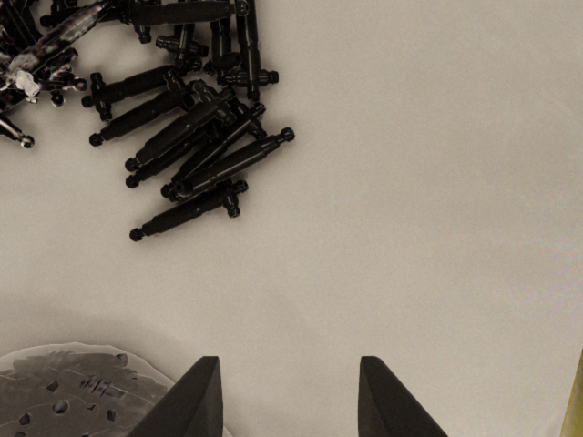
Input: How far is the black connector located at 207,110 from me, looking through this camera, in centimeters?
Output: 26.1 cm.
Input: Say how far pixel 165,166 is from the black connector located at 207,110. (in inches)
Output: 1.4 in.
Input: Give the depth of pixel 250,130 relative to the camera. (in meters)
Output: 0.269 m.
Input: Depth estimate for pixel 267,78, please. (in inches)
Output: 10.4 in.
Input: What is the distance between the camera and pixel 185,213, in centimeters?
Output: 27.9 cm.
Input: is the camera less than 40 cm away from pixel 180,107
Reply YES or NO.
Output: YES.
